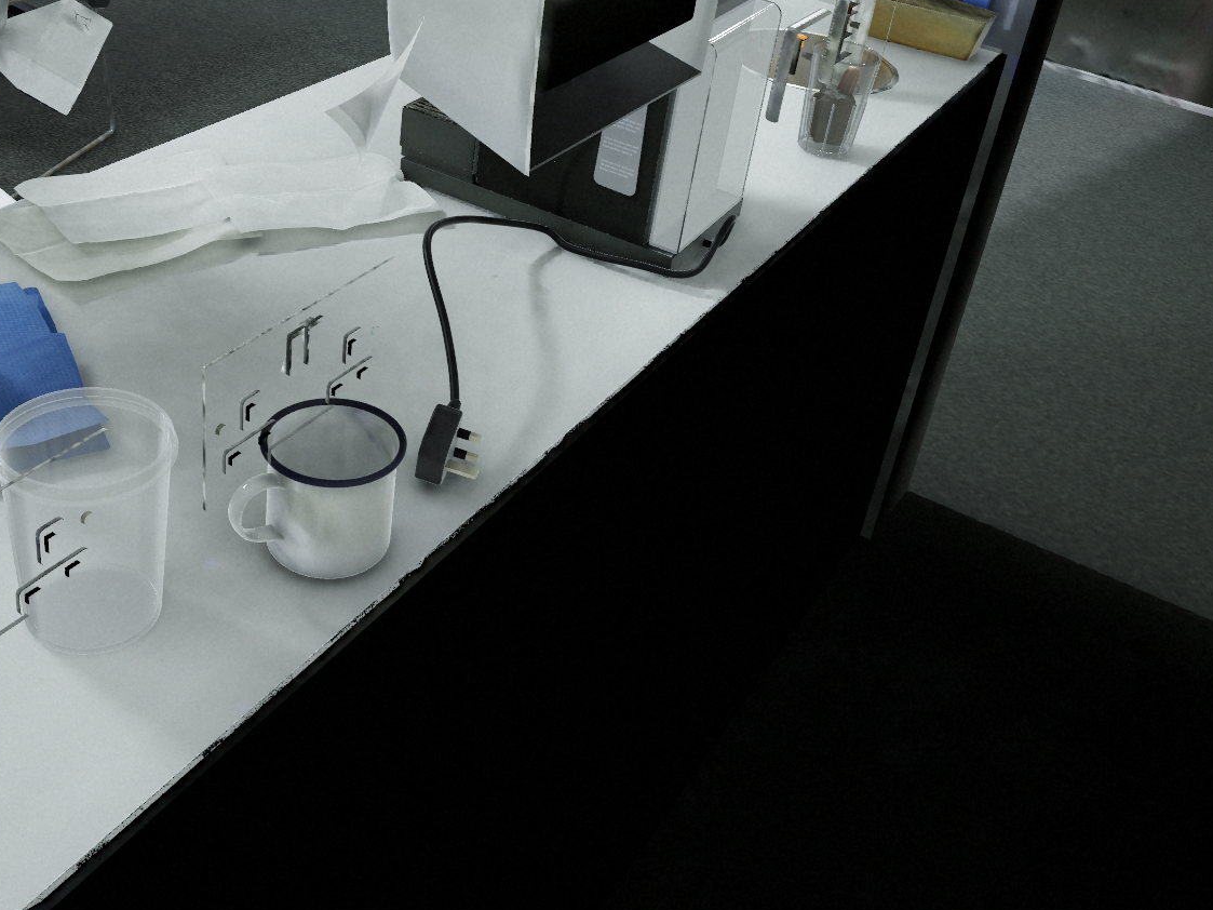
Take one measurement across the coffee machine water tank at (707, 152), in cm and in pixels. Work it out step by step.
Real size ≈ 22.5 cm
Edges: (687, 245), (740, 4)
Size in the image = √((740 − 687)² + (245 − 4)²) = 247 px
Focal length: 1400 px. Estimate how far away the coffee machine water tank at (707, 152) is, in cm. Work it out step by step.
Depth = focal length × real size ÷ size in the image = 1400 × 22.5 ÷ 247 = 127.5 cm
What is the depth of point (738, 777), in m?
1.97
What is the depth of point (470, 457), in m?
1.01
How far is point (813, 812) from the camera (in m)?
1.93
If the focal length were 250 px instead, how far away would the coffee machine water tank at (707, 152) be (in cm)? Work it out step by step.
Depth = focal length × real size ÷ size in the image = 250 × 22.5 ÷ 247 = 22.8 cm
